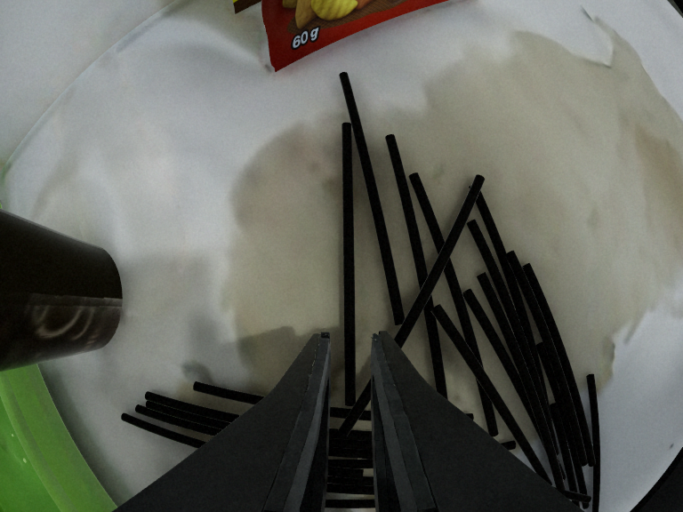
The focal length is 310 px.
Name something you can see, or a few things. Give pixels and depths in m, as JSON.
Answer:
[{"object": "black straw", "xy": [350, 387], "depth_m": 0.110}]

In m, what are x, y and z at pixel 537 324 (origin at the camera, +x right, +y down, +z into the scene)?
(0.080, 0.028, 0.108)

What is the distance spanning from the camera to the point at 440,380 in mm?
109

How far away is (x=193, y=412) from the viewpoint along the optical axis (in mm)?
110

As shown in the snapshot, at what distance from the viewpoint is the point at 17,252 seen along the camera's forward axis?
6.3 cm

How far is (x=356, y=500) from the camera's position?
0.104 m

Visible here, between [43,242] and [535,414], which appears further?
[535,414]

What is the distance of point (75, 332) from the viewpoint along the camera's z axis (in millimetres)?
91

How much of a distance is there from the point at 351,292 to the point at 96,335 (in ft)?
0.379

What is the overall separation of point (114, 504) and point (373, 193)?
21.9 cm

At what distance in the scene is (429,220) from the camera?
0.387 feet

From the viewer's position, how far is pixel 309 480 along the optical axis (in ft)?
0.223

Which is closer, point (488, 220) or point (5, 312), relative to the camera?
point (5, 312)

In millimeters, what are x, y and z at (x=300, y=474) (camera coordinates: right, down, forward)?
(-6, 34, 40)

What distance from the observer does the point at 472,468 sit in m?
0.035

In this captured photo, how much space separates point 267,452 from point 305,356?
0.037 meters

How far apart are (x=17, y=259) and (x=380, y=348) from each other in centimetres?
11.9

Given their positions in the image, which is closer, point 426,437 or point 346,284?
point 426,437
